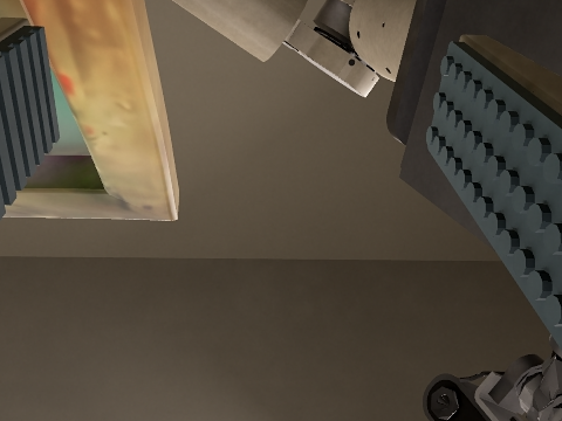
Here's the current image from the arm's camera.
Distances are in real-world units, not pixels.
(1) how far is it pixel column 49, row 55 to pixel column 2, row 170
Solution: 13.9 cm
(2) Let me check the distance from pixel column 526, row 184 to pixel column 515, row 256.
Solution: 0.8 cm
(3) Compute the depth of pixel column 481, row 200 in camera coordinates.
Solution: 7.6 cm
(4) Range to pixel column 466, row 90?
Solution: 8.1 cm
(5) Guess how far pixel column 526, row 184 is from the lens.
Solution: 6.6 cm
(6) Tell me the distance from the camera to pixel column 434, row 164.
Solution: 41.7 cm
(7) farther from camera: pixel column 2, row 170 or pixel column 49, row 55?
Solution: Pixel column 49, row 55
